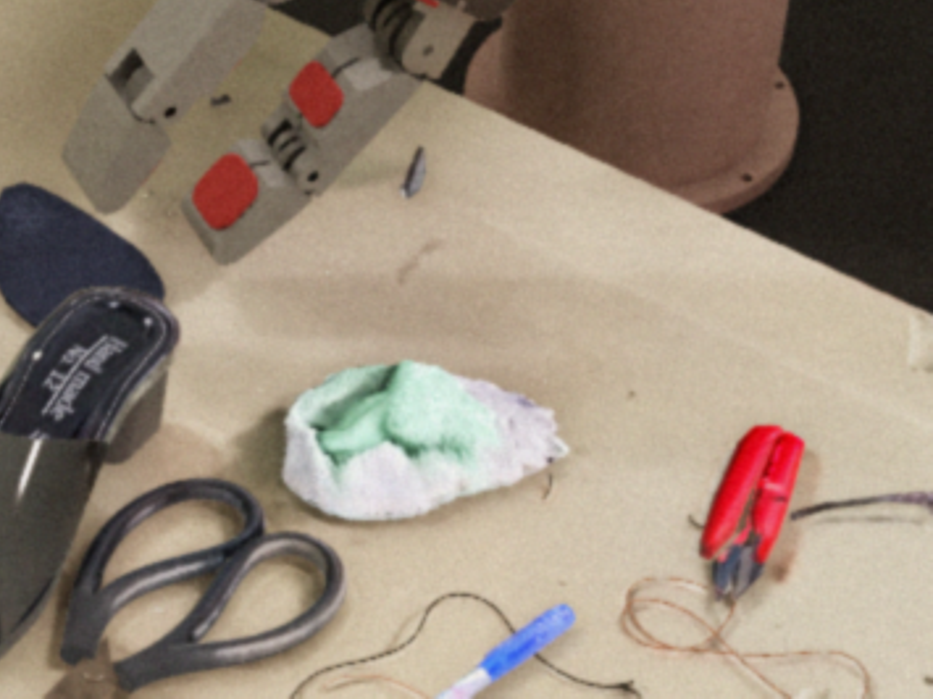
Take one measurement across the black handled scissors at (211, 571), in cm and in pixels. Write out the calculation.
Actual size: about 11.7 cm
Edges: (68, 608), (325, 543)
Apparent size = sqrt((325 - 68)^2 + (608 - 543)^2) = 265 px
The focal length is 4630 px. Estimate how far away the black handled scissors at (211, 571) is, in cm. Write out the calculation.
Depth = focal length * actual size / apparent size = 4630 * 11.7 / 265 = 204.4 cm
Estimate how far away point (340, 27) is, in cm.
270.7
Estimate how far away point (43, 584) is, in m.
1.925
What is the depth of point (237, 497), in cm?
198.7
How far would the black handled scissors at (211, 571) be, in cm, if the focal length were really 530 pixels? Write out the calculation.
Depth = focal length * actual size / apparent size = 530 * 11.7 / 265 = 23.4 cm
